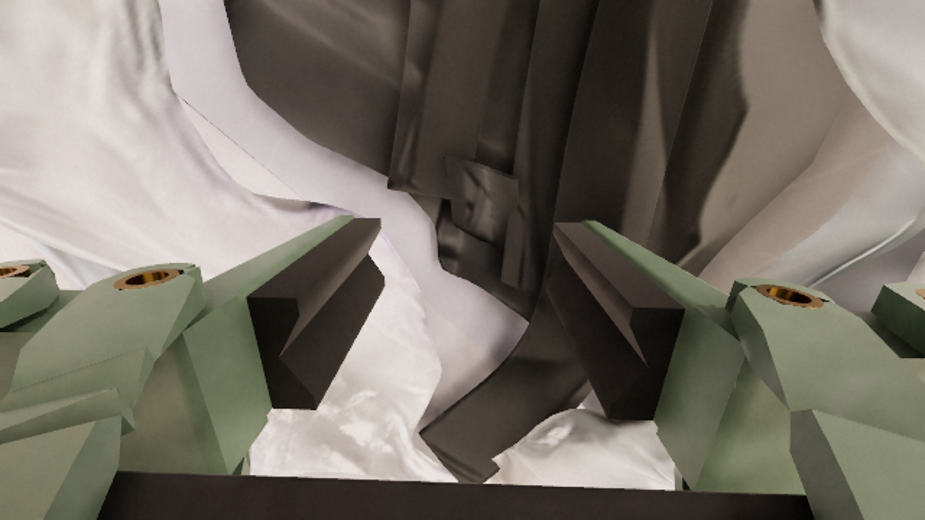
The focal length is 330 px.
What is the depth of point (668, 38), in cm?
10.1
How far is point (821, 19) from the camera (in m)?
0.08
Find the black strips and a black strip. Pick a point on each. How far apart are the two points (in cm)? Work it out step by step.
Black strips: pixel (454, 52), depth ≈ 12.2 cm
Black strip: pixel (471, 182), depth ≈ 14.2 cm
Difference in the image plane ≈ 4.4 cm
Depth difference = 14.2 - 12.2 = 2.0 cm
Straight-line distance = √(difference in the image plane² + depth difference²) = √(4.4² + 2.0²) = 4.8 cm
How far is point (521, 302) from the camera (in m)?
0.16
